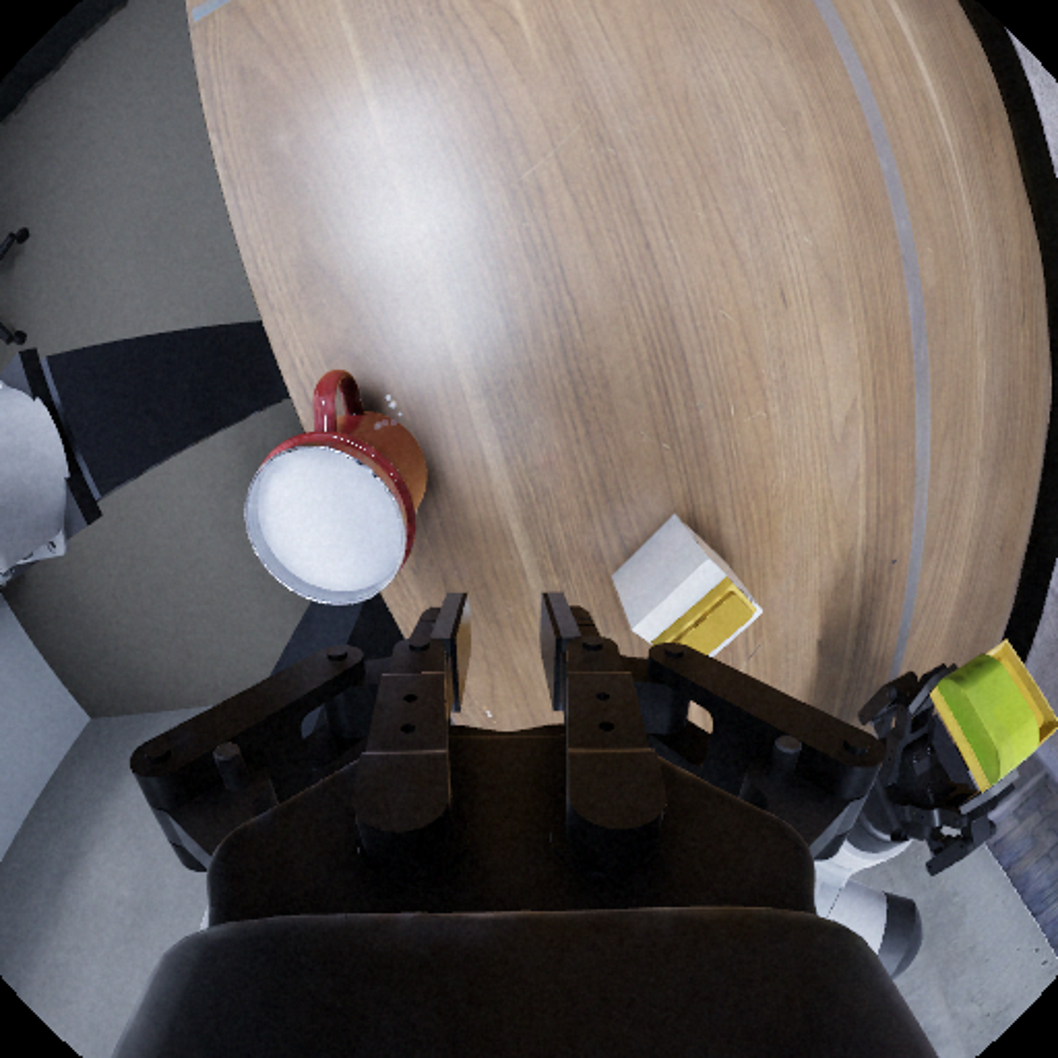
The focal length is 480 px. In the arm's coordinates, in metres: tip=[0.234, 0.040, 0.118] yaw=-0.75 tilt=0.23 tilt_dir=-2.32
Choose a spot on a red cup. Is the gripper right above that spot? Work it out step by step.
Red cup: pixel (412, 465)
Where the gripper would land: (504, 460)
Gap right in the picture ≈ -0.053 m
Gap up in the picture ≈ 0.008 m
Picture right, in the arm's axes = (cos(yaw), sin(yaw)) = (cos(-0.75), sin(-0.75)) = (0.732, -0.682)
Picture up, in the arm's axes = (-sin(yaw), cos(yaw)) = (0.682, 0.732)
Move = gap right × picture right + gap up × picture up = -0.053 × (0.732, -0.682) + 0.008 × (0.682, 0.732) = (-0.033, 0.042) m
Goal = tip + move = (0.234, 0.040) + (-0.033, 0.042) = (0.201, 0.082) m
Length of the move = √((-0.033)² + 0.042²) = 0.053 m
Lined up (within 0.02 m)? 0.053 ≥ 0.02, so no
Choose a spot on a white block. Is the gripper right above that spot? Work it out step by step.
White block: pixel (670, 558)
Where the gripper would land: (504, 460)
Gap right in the picture ≈ 0.106 m
Gap up in the picture ≈ -0.053 m
Picture right, in the arm's axes = (cos(yaw), sin(yaw)) = (cos(-0.75), sin(-0.75)) = (0.732, -0.682)
Picture up, in the arm's axes = (-sin(yaw), cos(yaw)) = (0.682, 0.732)
Move = gap right × picture right + gap up × picture up = 0.106 × (0.732, -0.682) + (-0.053) × (0.682, 0.732) = (0.041, -0.111) m
Goal = tip + move = (0.234, 0.040) + (0.041, -0.111) = (0.275, -0.071) m
Length of the move = √(0.041² + (-0.111)²) = 0.118 m
Lined up (within 0.02 m)? 0.118 ≥ 0.02, so no
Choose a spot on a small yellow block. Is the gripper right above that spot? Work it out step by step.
Small yellow block: pixel (703, 637)
Where the gripper would land: (504, 460)
Gap right in the picture ≈ 0.121 m
Gap up in the picture ≈ -0.086 m
Picture right, in the arm's axes = (cos(yaw), sin(yaw)) = (cos(-0.75), sin(-0.75)) = (0.732, -0.682)
Picture up, in the arm's axes = (-sin(yaw), cos(yaw)) = (0.682, 0.732)
Move = gap right × picture right + gap up × picture up = 0.121 × (0.732, -0.682) + (-0.086) × (0.682, 0.732) = (0.030, -0.145) m
Goal = tip + move = (0.234, 0.040) + (0.030, -0.145) = (0.264, -0.105) m
Length of the move = √(0.030² + (-0.145)²) = 0.148 m
Lined up (within 0.02 m)? 0.148 ≥ 0.02, so no
